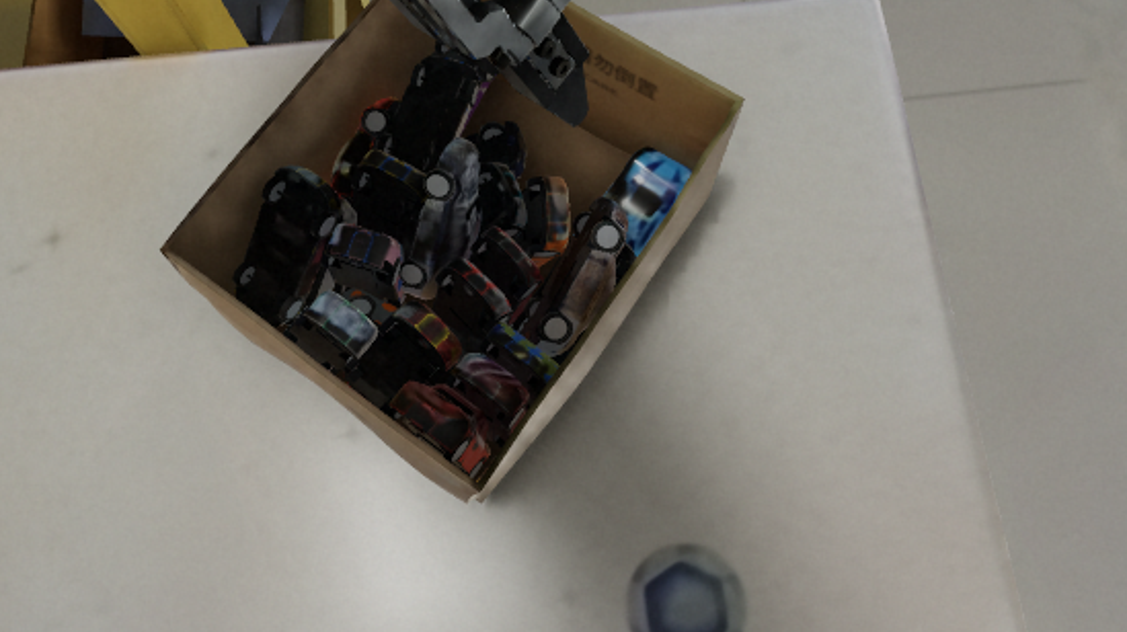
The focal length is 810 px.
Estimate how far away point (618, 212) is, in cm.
30.6
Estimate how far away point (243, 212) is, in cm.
32.0
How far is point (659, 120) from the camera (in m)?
0.328
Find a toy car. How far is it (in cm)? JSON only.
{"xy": [374, 267], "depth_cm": 30.4}
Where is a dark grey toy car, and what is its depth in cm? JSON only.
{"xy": [448, 204], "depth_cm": 30.6}
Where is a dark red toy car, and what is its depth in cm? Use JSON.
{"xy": [495, 395], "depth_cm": 28.5}
